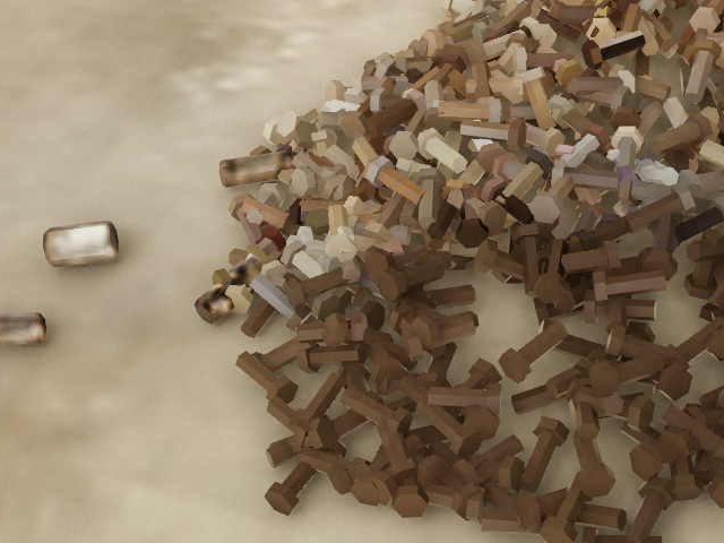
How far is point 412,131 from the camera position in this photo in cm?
32.5

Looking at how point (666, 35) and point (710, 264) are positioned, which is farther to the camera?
point (666, 35)

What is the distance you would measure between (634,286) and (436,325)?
0.113 ft

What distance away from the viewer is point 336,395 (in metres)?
0.291

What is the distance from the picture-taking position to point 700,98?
1.077 ft

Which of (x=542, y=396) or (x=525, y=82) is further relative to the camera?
(x=525, y=82)

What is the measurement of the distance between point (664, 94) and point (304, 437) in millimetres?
104

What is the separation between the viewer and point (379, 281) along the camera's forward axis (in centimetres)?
29.7

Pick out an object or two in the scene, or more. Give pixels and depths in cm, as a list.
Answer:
- short brown cylinder (261, 173): 34.4 cm

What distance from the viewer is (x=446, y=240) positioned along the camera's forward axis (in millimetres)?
312

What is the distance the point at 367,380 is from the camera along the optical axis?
29.9 centimetres

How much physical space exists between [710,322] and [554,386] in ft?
0.095

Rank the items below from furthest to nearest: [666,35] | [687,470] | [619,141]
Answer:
[666,35] > [619,141] > [687,470]

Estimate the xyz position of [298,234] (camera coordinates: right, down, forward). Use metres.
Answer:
(-0.012, -0.007, 0.321)

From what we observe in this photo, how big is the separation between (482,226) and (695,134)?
0.157ft

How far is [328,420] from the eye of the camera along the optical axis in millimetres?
285

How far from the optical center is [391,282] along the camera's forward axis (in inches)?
11.57

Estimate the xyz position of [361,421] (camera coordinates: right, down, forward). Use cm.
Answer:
(0.0, 2.6, 28.8)
